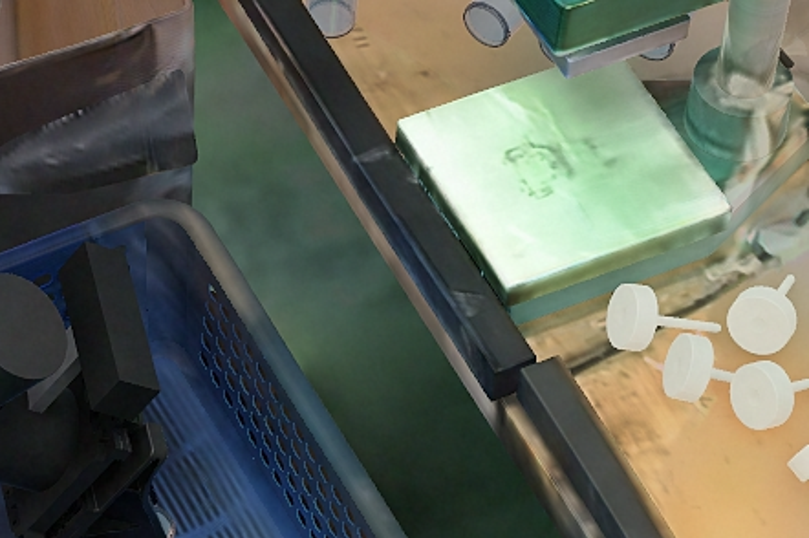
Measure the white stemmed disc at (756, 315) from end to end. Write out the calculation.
Real size ≈ 3.5 cm
Endpoints: (726, 317), (796, 313)
Size in the image = √((796 − 726)² + (317 − 313)²) = 70 px
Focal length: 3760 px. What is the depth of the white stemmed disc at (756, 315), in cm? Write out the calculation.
Depth = focal length × real size / size in the image = 3760 × 3.5 / 70 = 188.0 cm
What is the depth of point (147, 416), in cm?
213.4
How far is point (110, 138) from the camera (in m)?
2.105
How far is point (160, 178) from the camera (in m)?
2.227
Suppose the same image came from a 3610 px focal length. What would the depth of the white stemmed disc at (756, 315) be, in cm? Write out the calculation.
Depth = focal length × real size / size in the image = 3610 × 3.5 / 70 = 180.5 cm
